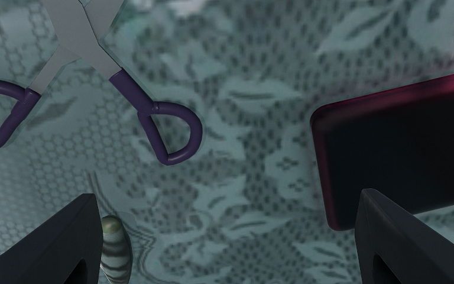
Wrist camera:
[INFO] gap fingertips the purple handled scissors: 0.11m
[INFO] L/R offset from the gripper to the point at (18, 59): left: 0.08m
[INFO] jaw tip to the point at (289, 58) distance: 0.11m
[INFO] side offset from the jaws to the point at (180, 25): left: 0.02m
